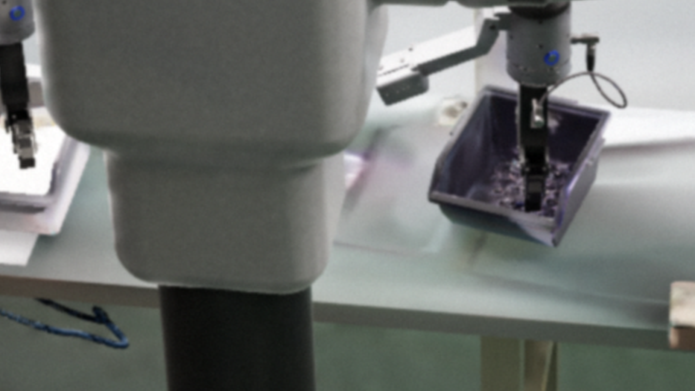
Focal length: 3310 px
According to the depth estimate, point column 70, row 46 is 255 centimetres from the camera.
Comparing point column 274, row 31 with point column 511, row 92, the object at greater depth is point column 511, row 92.
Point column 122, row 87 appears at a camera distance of 256 centimetres.
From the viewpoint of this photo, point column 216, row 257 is 269 centimetres away.
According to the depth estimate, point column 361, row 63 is 255 centimetres from the camera.
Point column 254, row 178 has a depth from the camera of 263 centimetres.
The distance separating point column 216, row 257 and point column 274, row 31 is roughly 26 centimetres.
